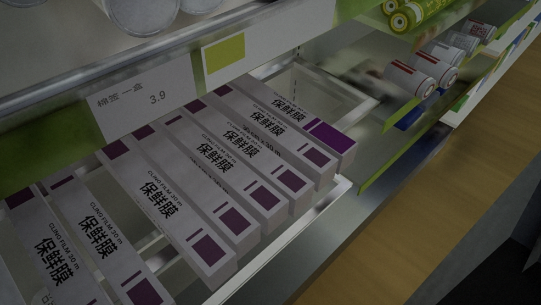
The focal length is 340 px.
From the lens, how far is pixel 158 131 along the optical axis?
1.736ft

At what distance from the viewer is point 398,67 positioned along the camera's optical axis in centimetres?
77.7

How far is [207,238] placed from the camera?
405 millimetres

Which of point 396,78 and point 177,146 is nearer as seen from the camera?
point 177,146

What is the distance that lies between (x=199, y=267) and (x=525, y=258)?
1.015 ft

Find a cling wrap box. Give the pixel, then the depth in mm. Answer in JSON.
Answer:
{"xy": [98, 238], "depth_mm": 401}

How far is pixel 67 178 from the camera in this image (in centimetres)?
46.1

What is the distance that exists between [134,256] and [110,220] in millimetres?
63

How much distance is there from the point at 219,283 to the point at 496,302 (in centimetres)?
29.7

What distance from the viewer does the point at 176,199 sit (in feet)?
1.450

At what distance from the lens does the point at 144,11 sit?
0.262m

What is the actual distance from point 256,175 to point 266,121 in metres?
0.116

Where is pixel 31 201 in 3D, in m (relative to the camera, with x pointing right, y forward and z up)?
(-0.311, 0.434, -0.064)

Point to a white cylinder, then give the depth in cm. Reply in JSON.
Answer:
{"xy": [424, 85], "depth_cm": 73.9}

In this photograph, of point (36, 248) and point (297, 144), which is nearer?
point (36, 248)

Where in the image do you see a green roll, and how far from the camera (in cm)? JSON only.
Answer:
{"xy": [413, 15], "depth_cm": 55.4}

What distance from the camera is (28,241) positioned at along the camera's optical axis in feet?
1.299

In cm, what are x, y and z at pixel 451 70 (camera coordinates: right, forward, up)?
(41.2, 77.0, 18.6)

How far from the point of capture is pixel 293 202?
0.453 m
